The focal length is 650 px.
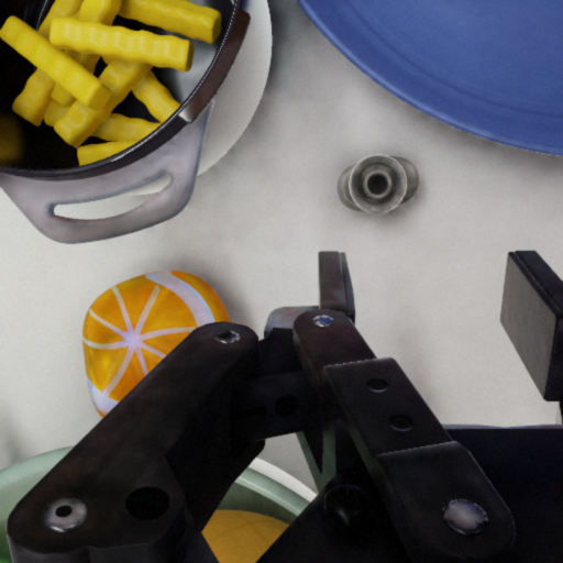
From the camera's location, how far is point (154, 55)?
0.729 feet

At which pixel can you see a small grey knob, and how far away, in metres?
(371, 179), 0.235 metres

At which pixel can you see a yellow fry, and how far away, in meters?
[103,35], 0.223 meters

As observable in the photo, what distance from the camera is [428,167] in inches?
9.58

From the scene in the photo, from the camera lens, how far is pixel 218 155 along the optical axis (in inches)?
9.11

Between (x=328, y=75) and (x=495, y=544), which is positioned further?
(x=328, y=75)

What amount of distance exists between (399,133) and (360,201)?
34 mm

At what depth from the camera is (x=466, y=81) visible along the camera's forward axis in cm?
23.0

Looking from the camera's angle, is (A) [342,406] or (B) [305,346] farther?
(B) [305,346]

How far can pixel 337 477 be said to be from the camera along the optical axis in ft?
0.315

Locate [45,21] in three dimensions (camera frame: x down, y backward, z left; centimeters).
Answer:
(-9.7, -24.3, 8.8)

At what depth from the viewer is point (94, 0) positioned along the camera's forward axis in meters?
0.228

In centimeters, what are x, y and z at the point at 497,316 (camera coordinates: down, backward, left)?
(1.3, -24.3, -8.1)

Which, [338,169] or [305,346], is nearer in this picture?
[305,346]

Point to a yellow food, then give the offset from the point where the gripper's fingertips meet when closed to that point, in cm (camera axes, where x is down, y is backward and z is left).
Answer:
(55, 63), offset (-7.5, -5.6, 11.7)

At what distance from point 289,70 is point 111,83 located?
0.066 meters

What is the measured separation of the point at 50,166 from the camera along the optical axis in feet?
0.789

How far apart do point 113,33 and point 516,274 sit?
0.508 ft

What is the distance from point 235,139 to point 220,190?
0.087 ft

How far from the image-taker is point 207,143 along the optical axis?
20.6 cm
